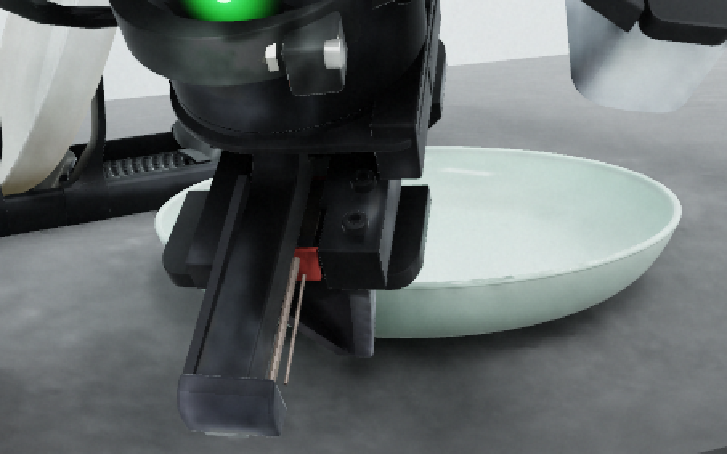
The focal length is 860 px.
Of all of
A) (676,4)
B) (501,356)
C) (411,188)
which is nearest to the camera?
(676,4)

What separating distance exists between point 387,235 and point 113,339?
143 mm

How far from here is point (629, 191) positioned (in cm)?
36.4

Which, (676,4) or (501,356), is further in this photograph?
(501,356)

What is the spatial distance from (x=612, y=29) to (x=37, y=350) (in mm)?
212

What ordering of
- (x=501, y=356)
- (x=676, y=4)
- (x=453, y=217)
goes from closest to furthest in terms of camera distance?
(x=676, y=4) < (x=501, y=356) < (x=453, y=217)

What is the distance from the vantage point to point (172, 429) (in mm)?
229

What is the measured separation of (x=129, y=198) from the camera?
43.8 cm

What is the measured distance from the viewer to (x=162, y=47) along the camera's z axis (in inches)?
6.26

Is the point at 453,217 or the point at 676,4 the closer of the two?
the point at 676,4

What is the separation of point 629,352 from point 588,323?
0.078 feet

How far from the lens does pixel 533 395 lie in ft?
0.798

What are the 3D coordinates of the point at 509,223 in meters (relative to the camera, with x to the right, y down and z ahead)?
(0.063, -0.001, 0.385)

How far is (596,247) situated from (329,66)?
0.224 meters

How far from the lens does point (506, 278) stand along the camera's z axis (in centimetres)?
25.1

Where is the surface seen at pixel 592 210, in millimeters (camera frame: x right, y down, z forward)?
(97, -7, 378)

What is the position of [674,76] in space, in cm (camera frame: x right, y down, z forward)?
(5.4, -2.6, 15.6)

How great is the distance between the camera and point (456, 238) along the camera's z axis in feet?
1.205

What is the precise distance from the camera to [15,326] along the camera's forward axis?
0.301m

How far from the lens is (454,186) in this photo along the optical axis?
1.399 ft

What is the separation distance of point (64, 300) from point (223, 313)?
19.0cm

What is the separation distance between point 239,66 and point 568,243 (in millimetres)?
227
